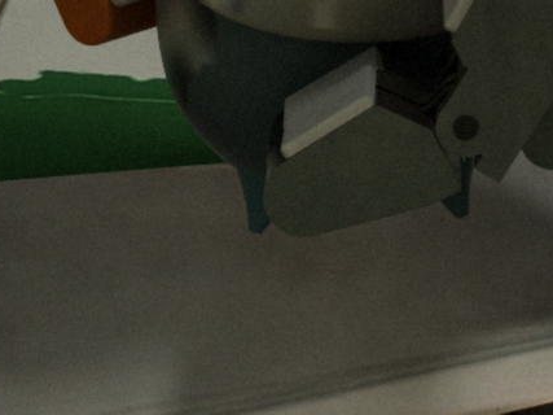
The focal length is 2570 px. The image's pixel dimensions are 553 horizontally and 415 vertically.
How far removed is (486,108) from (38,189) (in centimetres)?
21.4

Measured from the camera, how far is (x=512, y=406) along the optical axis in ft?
1.878

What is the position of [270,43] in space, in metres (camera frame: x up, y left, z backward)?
(0.035, 0.001, -0.547)

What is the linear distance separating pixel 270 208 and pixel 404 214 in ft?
0.558

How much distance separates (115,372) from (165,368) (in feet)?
0.037

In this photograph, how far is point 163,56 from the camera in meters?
0.576

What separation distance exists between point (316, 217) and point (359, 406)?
0.099 metres

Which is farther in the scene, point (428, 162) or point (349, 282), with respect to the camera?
point (349, 282)

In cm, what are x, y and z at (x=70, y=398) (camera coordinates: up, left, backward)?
(-4.4, 4.7, -58.6)

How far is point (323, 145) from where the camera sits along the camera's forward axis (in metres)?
0.482

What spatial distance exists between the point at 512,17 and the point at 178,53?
114 millimetres

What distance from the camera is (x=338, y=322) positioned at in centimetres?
60.6

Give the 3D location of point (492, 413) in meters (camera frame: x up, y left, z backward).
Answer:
(-0.046, -0.048, -0.571)

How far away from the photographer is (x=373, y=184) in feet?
1.588

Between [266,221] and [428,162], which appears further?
[266,221]

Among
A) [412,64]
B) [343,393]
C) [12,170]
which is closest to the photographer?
[412,64]

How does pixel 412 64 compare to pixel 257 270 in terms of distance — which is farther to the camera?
pixel 257 270

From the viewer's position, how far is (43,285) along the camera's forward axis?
0.626 meters

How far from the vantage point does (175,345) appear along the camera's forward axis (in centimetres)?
60.2

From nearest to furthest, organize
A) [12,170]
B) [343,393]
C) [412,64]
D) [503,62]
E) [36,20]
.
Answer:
[503,62], [412,64], [343,393], [12,170], [36,20]

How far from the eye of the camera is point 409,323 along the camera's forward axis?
60.2 cm

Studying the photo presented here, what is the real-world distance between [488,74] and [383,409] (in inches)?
4.81

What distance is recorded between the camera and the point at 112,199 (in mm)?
663
